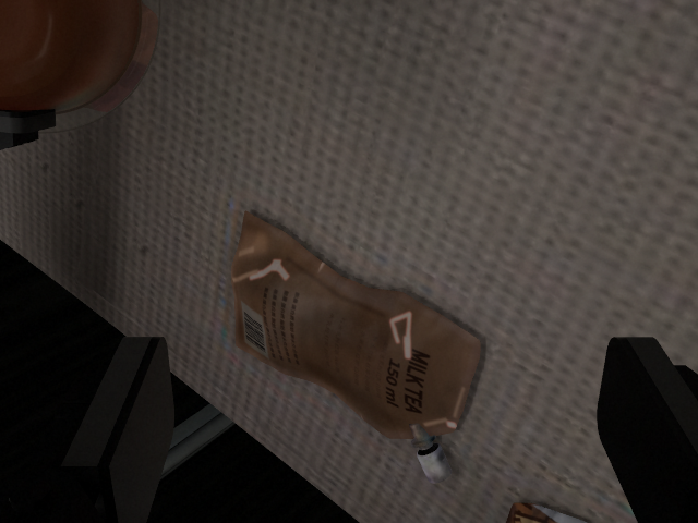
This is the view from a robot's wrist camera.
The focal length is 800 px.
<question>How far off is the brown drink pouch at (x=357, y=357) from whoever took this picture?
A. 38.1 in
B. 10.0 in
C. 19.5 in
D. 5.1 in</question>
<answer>C.</answer>
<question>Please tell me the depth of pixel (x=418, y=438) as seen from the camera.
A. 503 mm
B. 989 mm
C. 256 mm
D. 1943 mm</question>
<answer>A.</answer>
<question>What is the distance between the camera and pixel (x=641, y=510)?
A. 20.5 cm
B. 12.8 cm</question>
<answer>B.</answer>
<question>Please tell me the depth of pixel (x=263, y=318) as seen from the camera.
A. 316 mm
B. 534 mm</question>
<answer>B.</answer>
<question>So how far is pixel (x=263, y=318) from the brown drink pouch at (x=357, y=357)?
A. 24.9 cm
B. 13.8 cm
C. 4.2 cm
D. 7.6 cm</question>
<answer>D.</answer>
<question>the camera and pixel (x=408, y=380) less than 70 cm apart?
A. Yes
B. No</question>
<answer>A.</answer>
